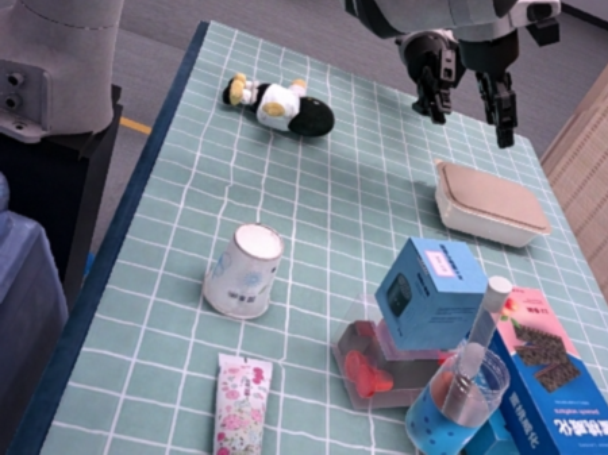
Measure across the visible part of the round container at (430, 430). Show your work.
Physical size ≈ 12.1 cm
Opposite edges: (419, 449), (495, 353)
Size in pixels = √((495 - 419)² + (449 - 353)²) = 122 px
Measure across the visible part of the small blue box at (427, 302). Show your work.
Physical size ≈ 12.7 cm
Opposite edges: (398, 350), (464, 242)
Size in pixels = √((464 - 398)² + (350 - 242)²) = 127 px
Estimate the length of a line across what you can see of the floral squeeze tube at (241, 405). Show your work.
Physical size ≈ 4.5 cm
Opposite edges: (216, 403), (265, 407)
Size in pixels = √((265 - 216)² + (407 - 403)²) = 49 px
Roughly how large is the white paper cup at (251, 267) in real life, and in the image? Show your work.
Physical size ≈ 10.2 cm
Opposite edges: (222, 313), (276, 231)
Size in pixels = √((276 - 222)² + (313 - 231)²) = 98 px
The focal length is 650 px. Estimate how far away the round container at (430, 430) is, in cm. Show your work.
Distance = focal length × physical size / size in pixels = 650 × 12.1 / 122 = 64.5 cm
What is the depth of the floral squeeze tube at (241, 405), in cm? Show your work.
Distance = focal length × physical size / size in pixels = 650 × 4.5 / 49 = 59.7 cm
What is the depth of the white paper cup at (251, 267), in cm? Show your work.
Distance = focal length × physical size / size in pixels = 650 × 10.2 / 98 = 67.7 cm
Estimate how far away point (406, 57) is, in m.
1.131
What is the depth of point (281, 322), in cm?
70.7
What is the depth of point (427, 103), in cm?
107.3
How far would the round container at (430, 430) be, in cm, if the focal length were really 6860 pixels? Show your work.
Distance = focal length × physical size / size in pixels = 6860 × 12.1 / 122 = 680.4 cm
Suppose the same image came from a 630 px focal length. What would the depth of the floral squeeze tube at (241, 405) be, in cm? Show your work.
Distance = focal length × physical size / size in pixels = 630 × 4.5 / 49 = 57.9 cm
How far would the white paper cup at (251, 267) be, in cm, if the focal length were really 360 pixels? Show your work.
Distance = focal length × physical size / size in pixels = 360 × 10.2 / 98 = 37.5 cm
